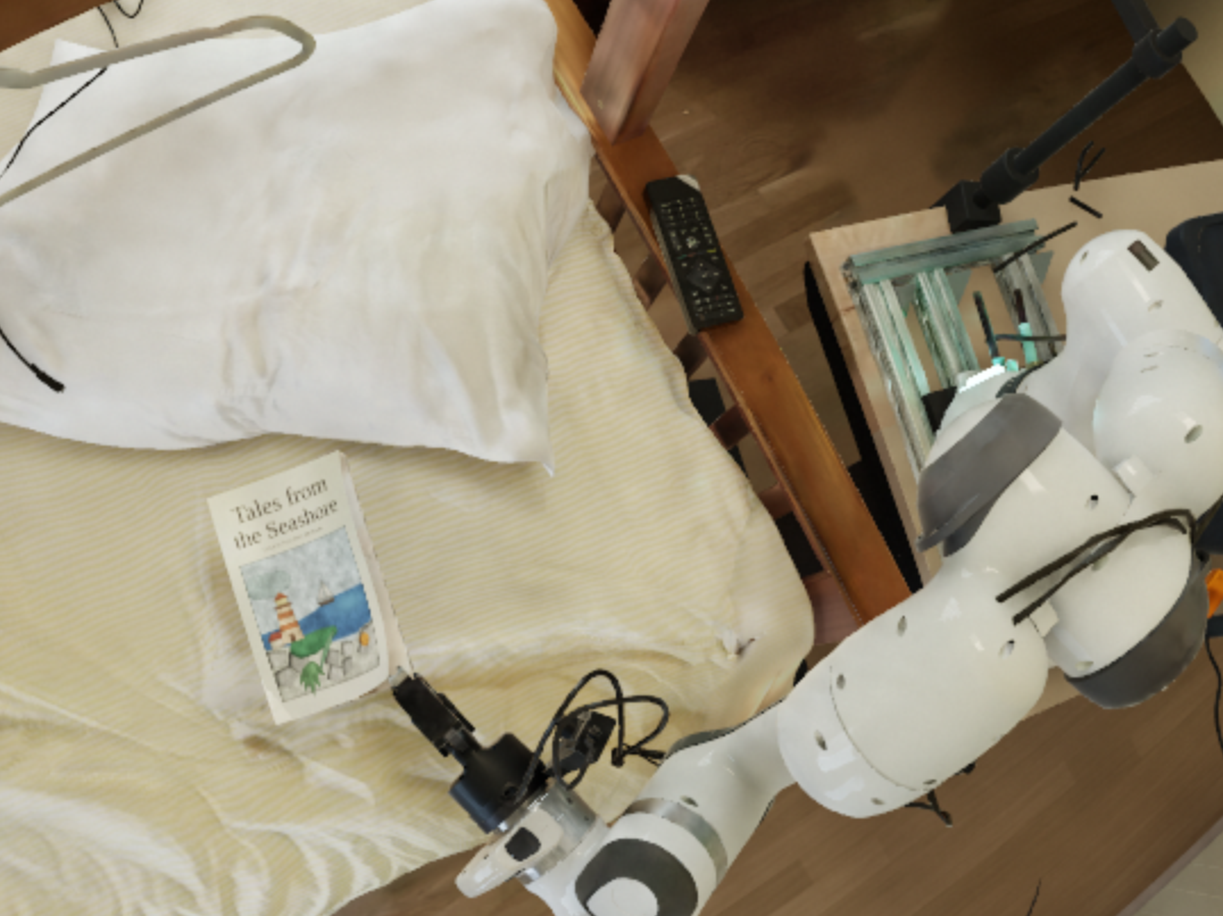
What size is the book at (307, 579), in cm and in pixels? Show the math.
True size ≈ 20.0 cm
Endpoints: (274, 475), (346, 702)
Size in the image = √((346 − 274)² + (702 − 475)²) = 238 px
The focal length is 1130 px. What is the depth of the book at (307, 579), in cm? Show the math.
Depth = focal length × true size / size in the image = 1130 × 20.0 / 238 = 95.0 cm
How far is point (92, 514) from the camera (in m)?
1.071
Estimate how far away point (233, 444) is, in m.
1.106
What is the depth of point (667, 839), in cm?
81.5
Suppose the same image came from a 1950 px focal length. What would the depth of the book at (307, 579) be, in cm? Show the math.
Depth = focal length × true size / size in the image = 1950 × 20.0 / 238 = 163.9 cm
